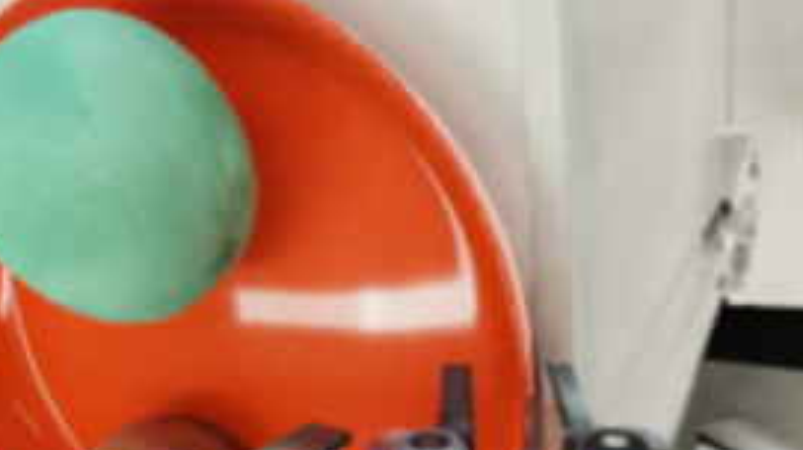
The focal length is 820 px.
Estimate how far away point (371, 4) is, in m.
0.18
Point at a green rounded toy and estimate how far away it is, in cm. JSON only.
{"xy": [66, 167], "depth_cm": 15.2}
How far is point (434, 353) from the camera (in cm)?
19.9
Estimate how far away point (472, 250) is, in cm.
18.6
